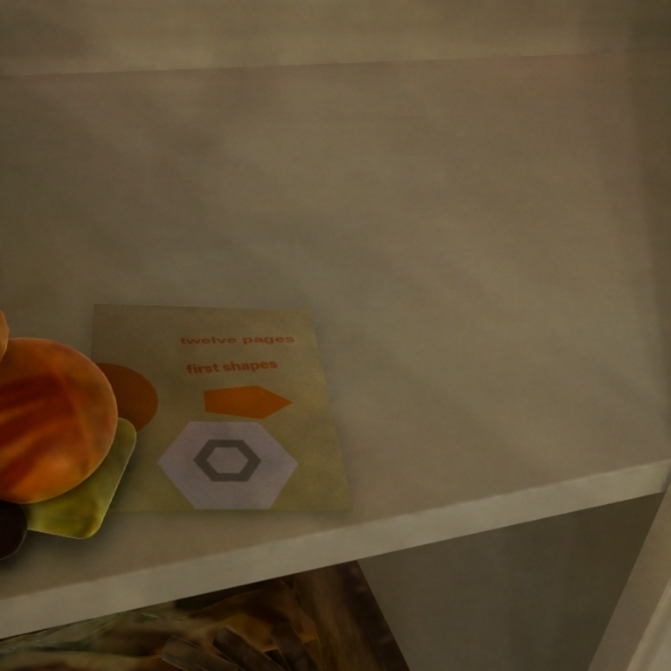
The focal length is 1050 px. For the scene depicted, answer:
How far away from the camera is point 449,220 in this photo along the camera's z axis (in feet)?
1.883

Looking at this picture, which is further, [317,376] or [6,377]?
[317,376]

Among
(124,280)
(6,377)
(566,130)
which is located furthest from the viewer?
(566,130)

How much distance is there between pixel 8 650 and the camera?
59.1cm

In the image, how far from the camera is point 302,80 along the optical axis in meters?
0.698

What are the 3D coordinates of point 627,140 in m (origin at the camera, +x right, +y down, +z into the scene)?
(0.192, -0.128, 0.686)

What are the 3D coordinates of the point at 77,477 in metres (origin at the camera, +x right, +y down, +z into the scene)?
(-0.085, 0.047, 0.344)

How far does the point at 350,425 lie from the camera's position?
430 millimetres

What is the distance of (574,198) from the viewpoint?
61.2 centimetres

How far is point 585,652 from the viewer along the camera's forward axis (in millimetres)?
704

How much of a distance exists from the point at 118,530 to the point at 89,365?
60mm

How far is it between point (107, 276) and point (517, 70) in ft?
1.293

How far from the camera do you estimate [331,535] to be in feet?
1.260

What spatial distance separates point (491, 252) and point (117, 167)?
209 mm

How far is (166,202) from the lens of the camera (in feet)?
1.814

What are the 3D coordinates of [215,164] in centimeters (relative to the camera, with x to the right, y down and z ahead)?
(-6.8, -9.7, 59.2)

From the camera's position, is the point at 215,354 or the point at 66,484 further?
the point at 215,354

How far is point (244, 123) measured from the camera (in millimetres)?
637

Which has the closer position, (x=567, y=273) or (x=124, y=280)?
(x=124, y=280)

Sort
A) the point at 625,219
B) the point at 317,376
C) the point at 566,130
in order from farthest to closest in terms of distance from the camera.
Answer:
1. the point at 566,130
2. the point at 625,219
3. the point at 317,376

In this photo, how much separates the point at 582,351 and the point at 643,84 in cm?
35.3

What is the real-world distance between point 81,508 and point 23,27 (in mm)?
393

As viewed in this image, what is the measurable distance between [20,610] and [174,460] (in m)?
0.080
